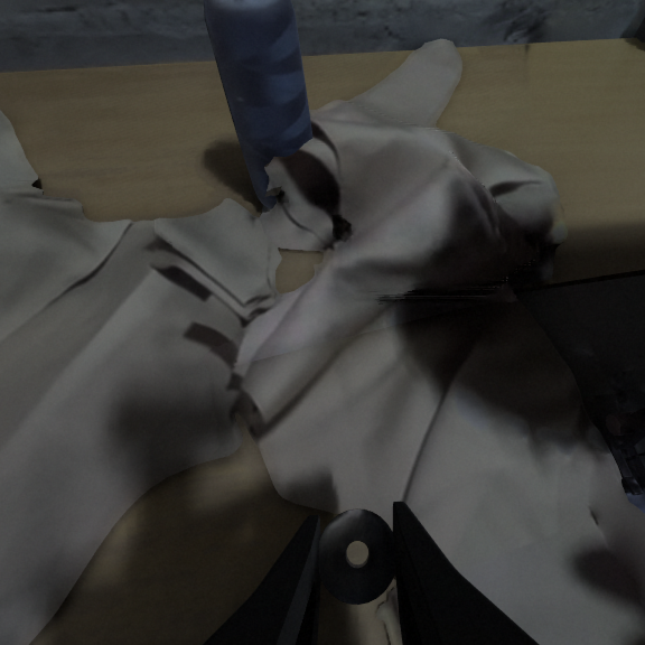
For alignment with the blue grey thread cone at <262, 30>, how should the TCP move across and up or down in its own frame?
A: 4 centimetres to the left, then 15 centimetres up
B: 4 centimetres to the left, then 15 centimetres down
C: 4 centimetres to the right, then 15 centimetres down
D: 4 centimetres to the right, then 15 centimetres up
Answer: A
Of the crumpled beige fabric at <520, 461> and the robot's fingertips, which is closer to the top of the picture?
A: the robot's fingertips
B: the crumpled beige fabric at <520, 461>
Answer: B
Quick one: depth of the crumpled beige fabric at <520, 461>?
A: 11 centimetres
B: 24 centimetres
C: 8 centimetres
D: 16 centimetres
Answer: D
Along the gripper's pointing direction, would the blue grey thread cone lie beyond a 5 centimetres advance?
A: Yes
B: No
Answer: A
